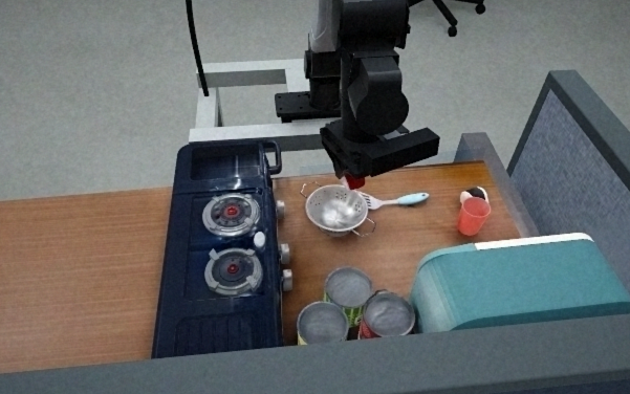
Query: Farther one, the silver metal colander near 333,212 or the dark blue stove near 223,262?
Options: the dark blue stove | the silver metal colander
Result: the silver metal colander
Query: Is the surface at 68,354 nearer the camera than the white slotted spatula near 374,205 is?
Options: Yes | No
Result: Yes
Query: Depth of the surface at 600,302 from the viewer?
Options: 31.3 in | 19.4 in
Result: 19.4 in
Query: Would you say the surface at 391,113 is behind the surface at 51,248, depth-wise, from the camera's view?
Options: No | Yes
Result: No
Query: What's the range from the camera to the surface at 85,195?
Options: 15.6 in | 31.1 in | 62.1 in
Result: 31.1 in
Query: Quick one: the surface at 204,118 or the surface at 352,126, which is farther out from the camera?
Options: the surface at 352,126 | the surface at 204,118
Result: the surface at 204,118
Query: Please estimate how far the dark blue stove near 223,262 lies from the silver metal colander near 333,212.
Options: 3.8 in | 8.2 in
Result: 8.2 in
